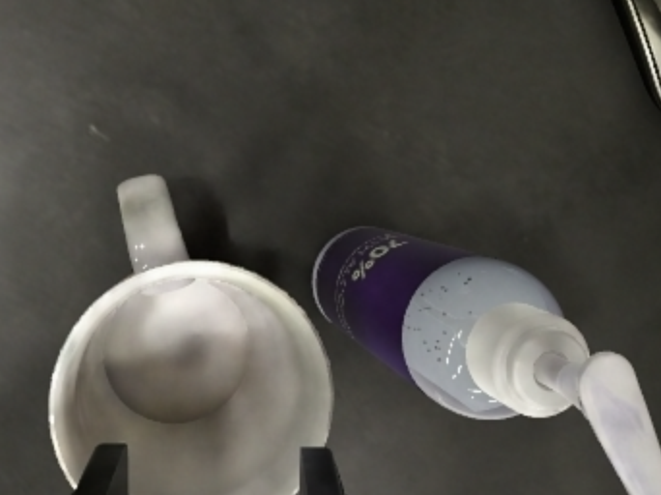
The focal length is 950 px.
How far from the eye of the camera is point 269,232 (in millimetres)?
408

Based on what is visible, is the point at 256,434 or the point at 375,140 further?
the point at 375,140

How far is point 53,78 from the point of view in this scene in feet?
1.252

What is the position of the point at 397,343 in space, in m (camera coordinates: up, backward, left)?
(-0.029, -0.292, -0.020)

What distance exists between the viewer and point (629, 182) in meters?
0.444

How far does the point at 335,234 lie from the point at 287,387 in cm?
8.5

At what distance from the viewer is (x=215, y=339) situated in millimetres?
396

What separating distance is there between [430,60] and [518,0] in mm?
49

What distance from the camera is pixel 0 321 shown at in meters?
0.386

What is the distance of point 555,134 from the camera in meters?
0.434

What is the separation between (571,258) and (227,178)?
0.527 ft

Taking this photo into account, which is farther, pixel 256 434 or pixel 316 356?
pixel 256 434

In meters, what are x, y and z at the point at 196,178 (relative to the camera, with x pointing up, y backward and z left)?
(0.029, -0.399, 0.057)

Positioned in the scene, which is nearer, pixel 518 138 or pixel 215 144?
pixel 215 144

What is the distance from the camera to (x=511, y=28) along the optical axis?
42.4 centimetres

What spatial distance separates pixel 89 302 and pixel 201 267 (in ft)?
0.351

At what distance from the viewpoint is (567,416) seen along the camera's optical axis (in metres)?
0.447
